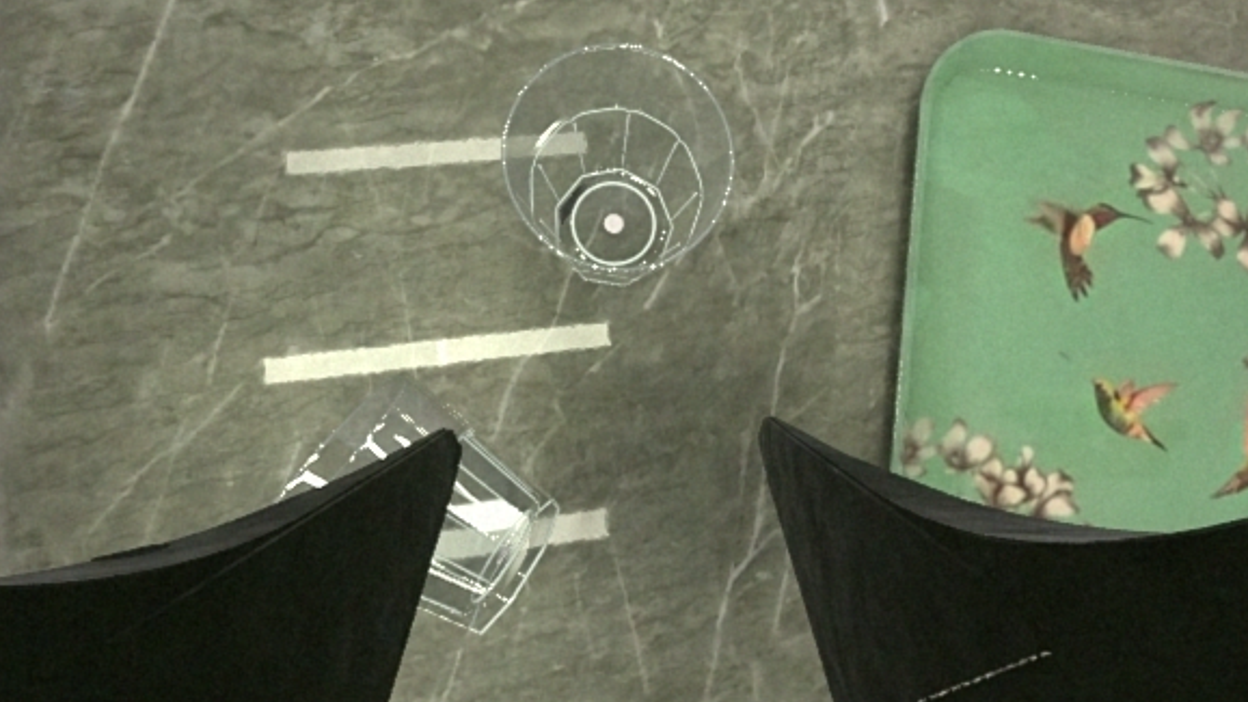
Operator: Does the clear glass at (638, 184) stretch wider than 10 centimetres? True or false?
Robot: false
Operator: Report the depth value at the clear glass at (638, 184).
Robot: 25.9 centimetres
